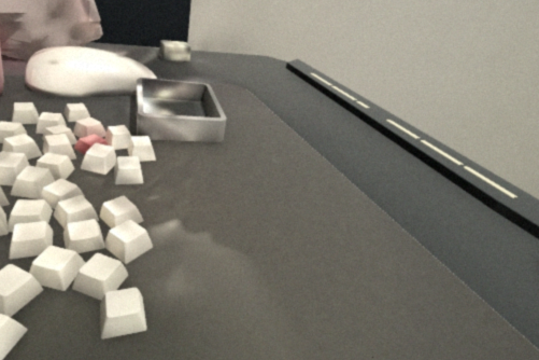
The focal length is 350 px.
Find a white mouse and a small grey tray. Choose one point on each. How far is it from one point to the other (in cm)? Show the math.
White mouse: pixel (91, 66), depth ≈ 34.2 cm
Small grey tray: pixel (174, 99), depth ≈ 37.4 cm
Offset across the image ≈ 7.7 cm
Depth offset = 37.4 − 34.2 = 3.2 cm
Total distance = √(offset across the image² + depth offset²) = √(7.7² + 3.2²) = 8.3 cm
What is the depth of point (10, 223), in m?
0.18
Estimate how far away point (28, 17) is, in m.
0.37
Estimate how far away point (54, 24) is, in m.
0.39
